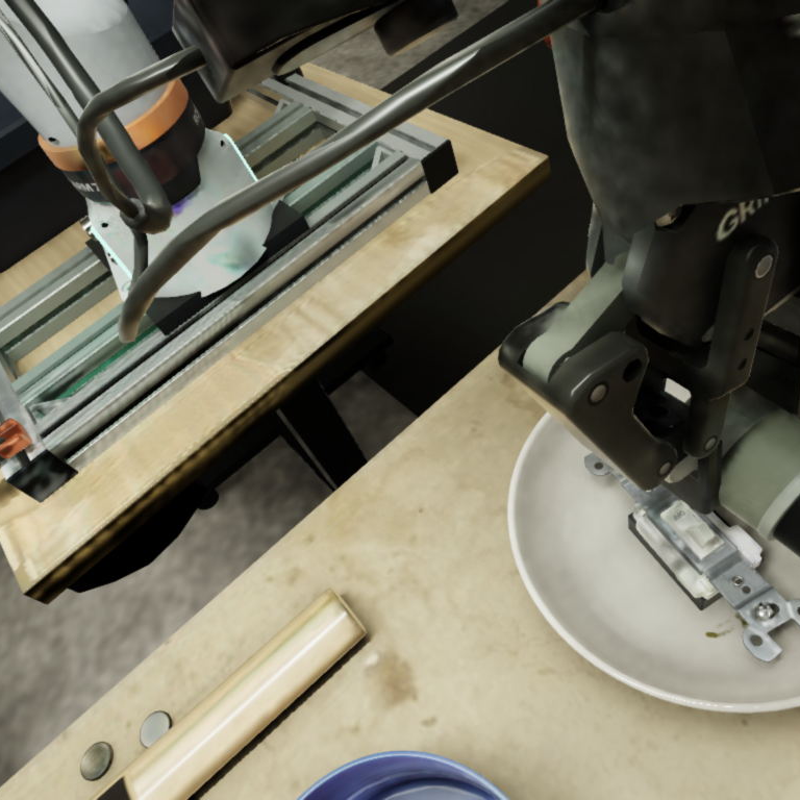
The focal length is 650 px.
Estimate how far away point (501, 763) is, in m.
0.252
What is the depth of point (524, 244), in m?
1.794
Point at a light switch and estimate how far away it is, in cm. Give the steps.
Pixel: (723, 559)
Edges: (669, 574), (726, 521)
Apparent size = sqrt((726 - 669)^2 + (574 - 521)^2) = 78 px
Real size: about 3.2 cm
Distance from the camera = focal length * real size / apparent size = 650 * 3.2 / 78 = 26.7 cm
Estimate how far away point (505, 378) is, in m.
0.362
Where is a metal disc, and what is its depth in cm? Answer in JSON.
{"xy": [101, 752], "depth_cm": 29.5}
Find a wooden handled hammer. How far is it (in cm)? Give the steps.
Pixel: (313, 643)
Edges: (210, 692), (251, 739)
Apparent size = sqrt((251 - 210)^2 + (739 - 692)^2) = 62 px
Real size: about 2.7 cm
Distance from the camera = focal length * real size / apparent size = 650 * 2.7 / 62 = 28.3 cm
